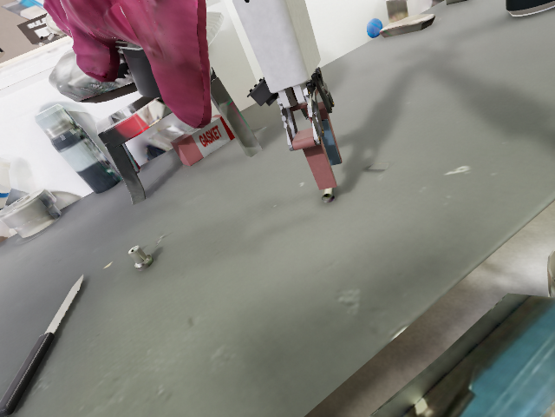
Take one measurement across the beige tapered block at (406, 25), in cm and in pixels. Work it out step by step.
Actual span ≈ 16.6 cm
Edges: (379, 33), (435, 17)
Span in the image = √((435 - 379)² + (33 - 17)²) = 58 px
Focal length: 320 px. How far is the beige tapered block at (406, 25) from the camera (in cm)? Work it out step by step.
Distance = focal length × actual span / span in the image = 320 × 16.6 / 58 = 91.6 cm
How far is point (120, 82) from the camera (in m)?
0.572
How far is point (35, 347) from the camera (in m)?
0.360
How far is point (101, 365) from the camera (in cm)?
31.4
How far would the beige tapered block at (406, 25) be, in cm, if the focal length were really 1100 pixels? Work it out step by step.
Distance = focal length × actual span / span in the image = 1100 × 16.6 / 58 = 314.8 cm
